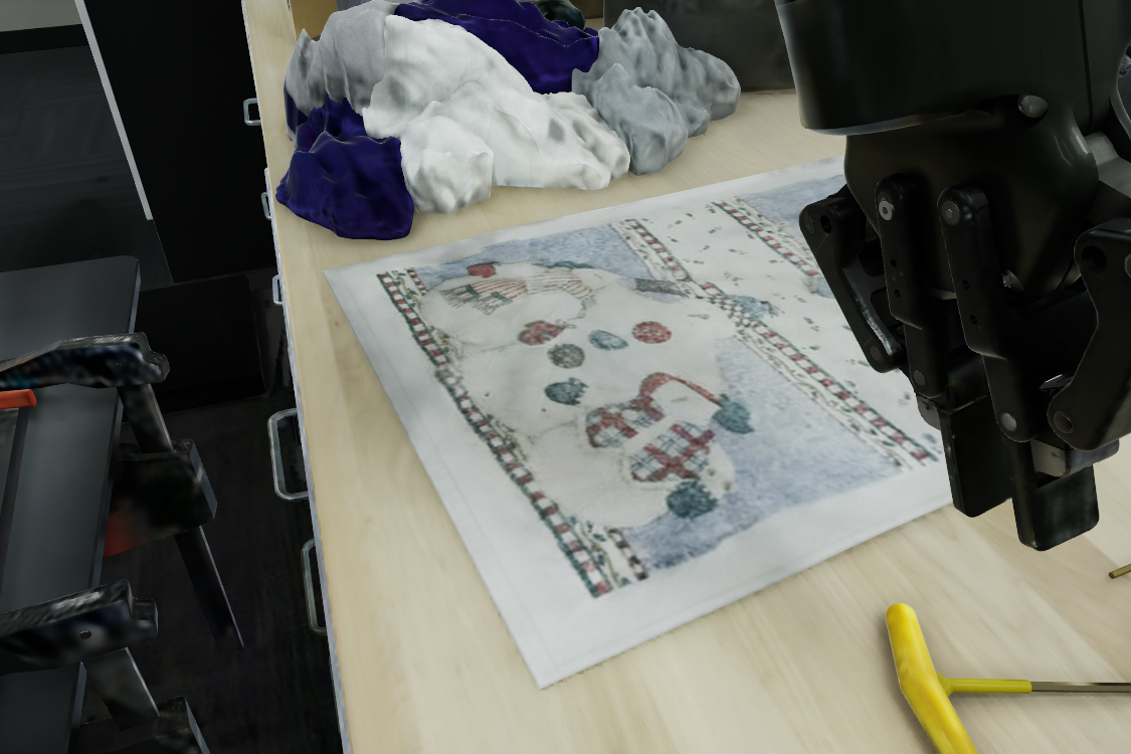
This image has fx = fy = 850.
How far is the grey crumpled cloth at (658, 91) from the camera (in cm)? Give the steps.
Physical span ≈ 11.9 cm
Opposite edges: (607, 27), (693, 136)
Span in the image = √((693 − 607)² + (136 − 27)²) = 139 px
Depth = focal length × physical span ÷ span in the image = 850 × 11.9 ÷ 139 = 72.8 cm
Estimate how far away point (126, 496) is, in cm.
53.8
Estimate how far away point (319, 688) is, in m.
1.312
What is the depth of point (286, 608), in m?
1.435
